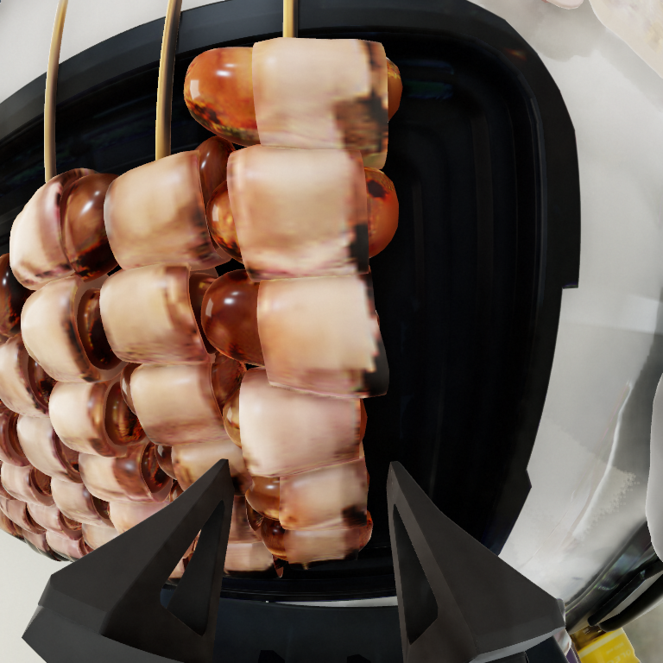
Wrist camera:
(1) How far off is the bacon skewer located at 320,179 from whoever took this picture?
Solution: 7.4 centimetres
(2) Not the pixel distance, the real one: how far is the spot at pixel 110,405 from the bacon skewer located at 320,179?
Solution: 10.7 centimetres
(3) Say how far the spot at pixel 539,647 is from the spot at pixel 459,129.
Solution: 35.1 centimetres
(4) Quick one: the spot at pixel 106,289 or the spot at pixel 416,451, which is farther out from the camera?
Solution: The spot at pixel 416,451
(5) Can you measure the spot at pixel 199,174 to the spot at pixel 426,85?
Solution: 7.7 centimetres
(6) Report the depth value at the spot at pixel 110,405.
Solution: 10.6 centimetres
(7) am i right that the spot at pixel 199,174 is further from camera than the spot at pixel 539,647
Solution: No
(8) Estimate the camera's range to the spot at pixel 459,129.
Solution: 9.7 centimetres
